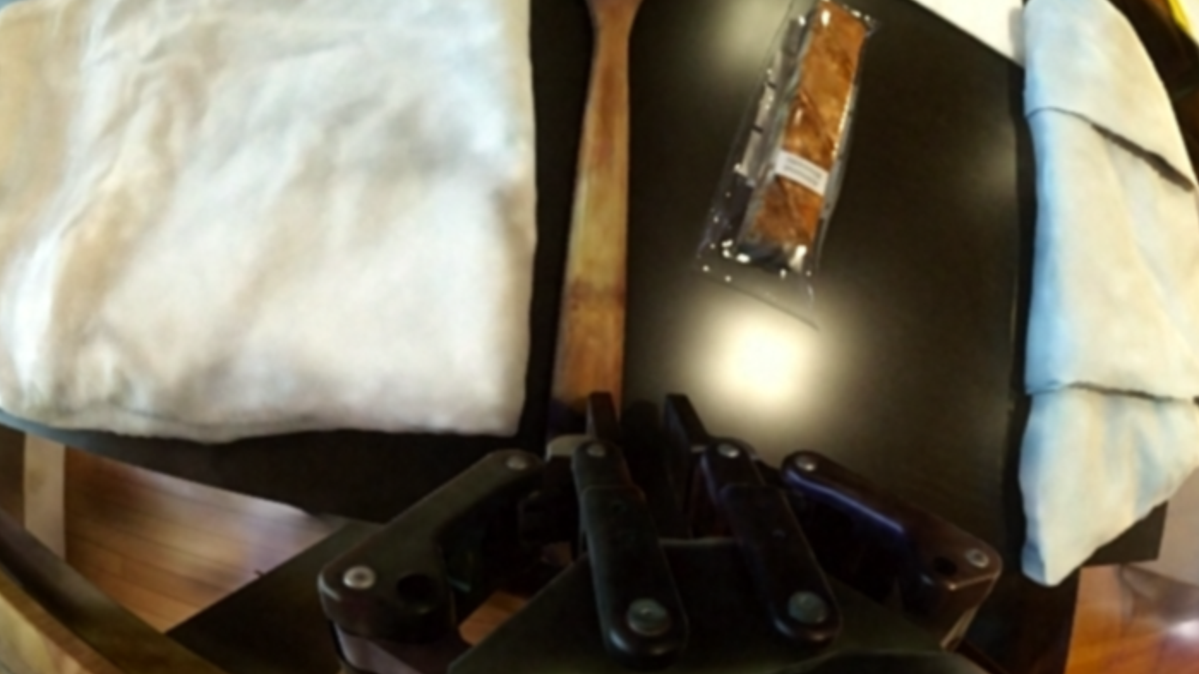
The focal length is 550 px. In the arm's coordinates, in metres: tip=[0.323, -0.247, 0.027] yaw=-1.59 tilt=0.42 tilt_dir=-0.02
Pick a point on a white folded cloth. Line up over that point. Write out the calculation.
White folded cloth: pixel (143, 122)
Where the gripper would land: (630, 418)
Offset right in the image ≈ -0.208 m
Offset up in the image ≈ 0.121 m
Image right, in the arm's axes = (cos(yaw), sin(yaw)) = (cos(-1.59), sin(-1.59)) = (-0.019, -1.000)
Image up, in the arm's axes = (-sin(yaw), cos(yaw)) = (1.000, -0.019)
Move = offset right × image right + offset up × image up = -0.208 × (-0.019, -1.000) + 0.121 × (1.000, -0.019) = (0.125, 0.206) m
Goal = tip + move = (0.323, -0.247) + (0.125, 0.206) = (0.448, -0.041) m
Length of the move = √(0.125² + 0.206²) = 0.241 m
Lined up before the move (within 0.02 m)? 0.241 ≥ 0.02, so no
